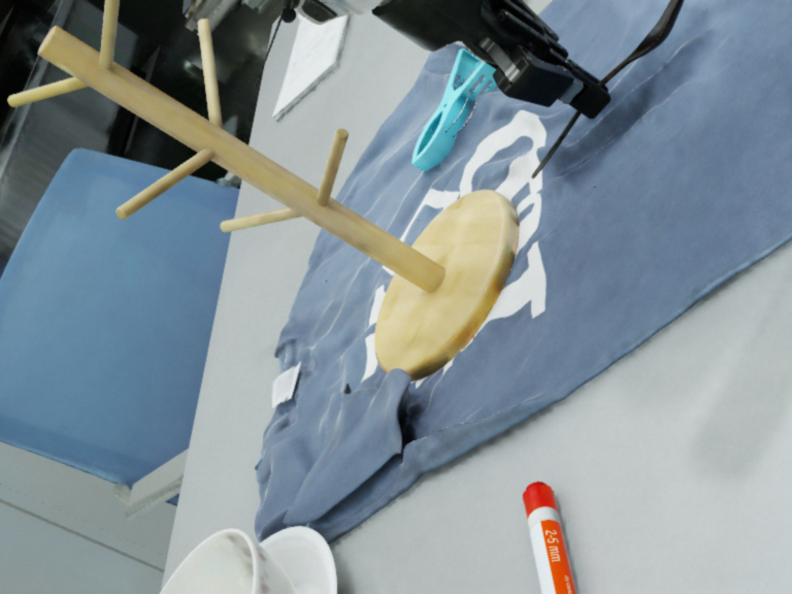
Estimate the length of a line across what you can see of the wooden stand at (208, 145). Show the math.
True size ≈ 35.7 cm
Opposite edges: (40, 45), (489, 312)
Size in the image = √((489 − 40)² + (312 − 45)²) = 522 px
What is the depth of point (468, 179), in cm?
115.0
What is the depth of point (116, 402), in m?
1.75
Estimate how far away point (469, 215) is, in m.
1.09
